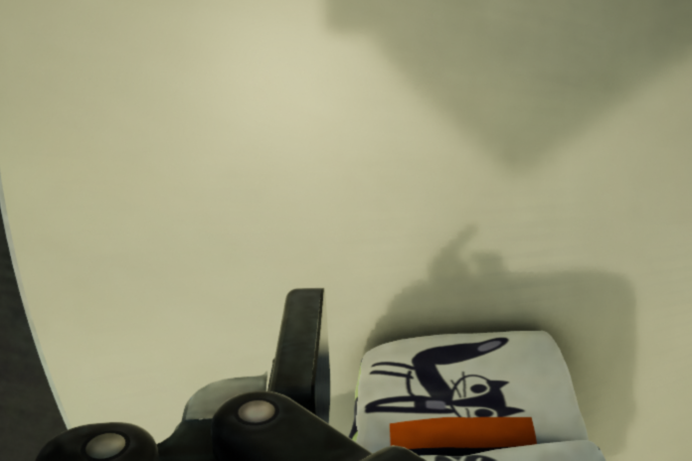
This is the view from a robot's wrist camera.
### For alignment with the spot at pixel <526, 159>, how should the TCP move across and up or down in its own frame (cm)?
right: 2.5, down: 1.8

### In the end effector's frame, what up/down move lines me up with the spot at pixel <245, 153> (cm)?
down: 1.6

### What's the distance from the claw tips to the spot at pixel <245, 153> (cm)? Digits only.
17.3

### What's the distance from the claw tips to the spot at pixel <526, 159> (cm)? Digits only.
15.5

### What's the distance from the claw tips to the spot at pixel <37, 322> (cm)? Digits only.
24.2

